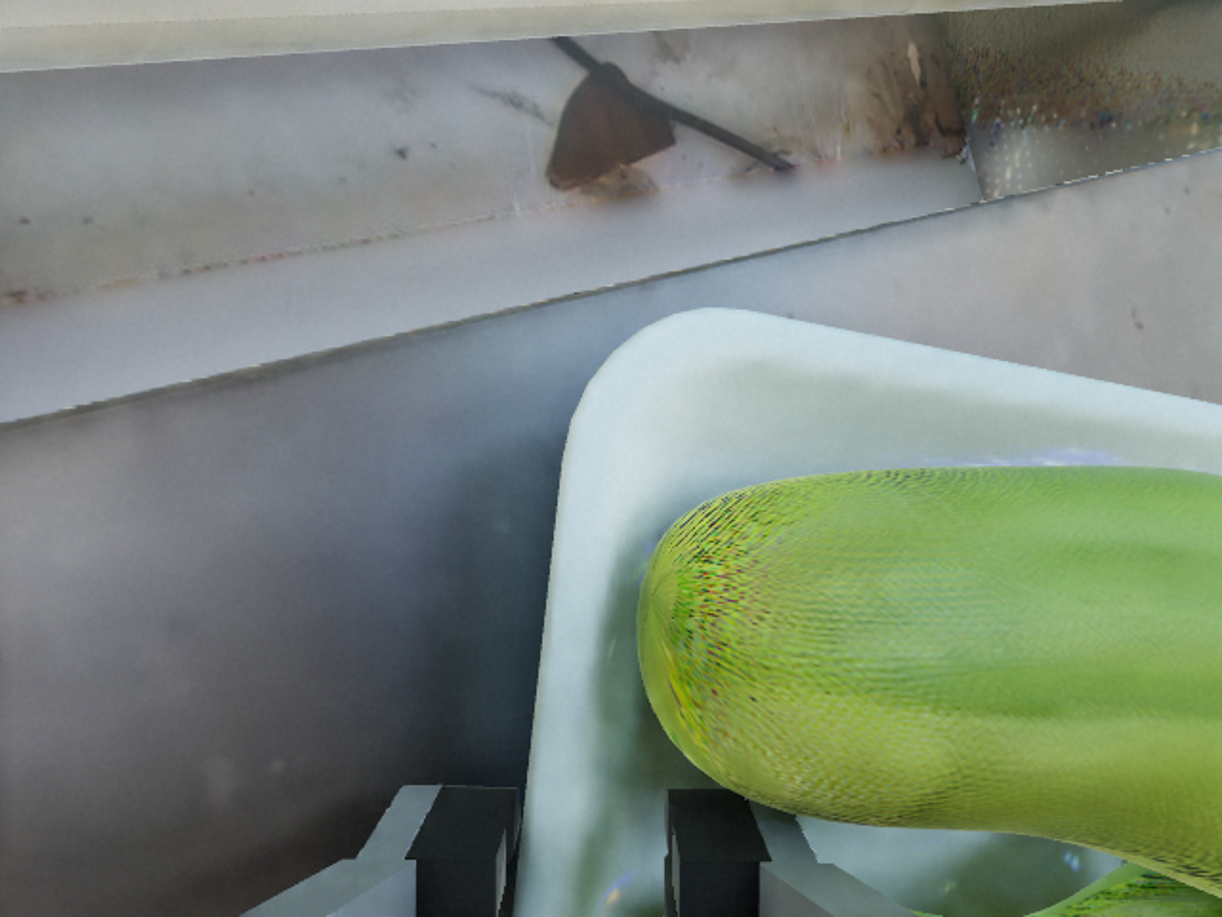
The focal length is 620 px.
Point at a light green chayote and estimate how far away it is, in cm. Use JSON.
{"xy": [1045, 635], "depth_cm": 6.5}
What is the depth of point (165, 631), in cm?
8.4
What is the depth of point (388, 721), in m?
0.093
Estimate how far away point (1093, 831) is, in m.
0.071
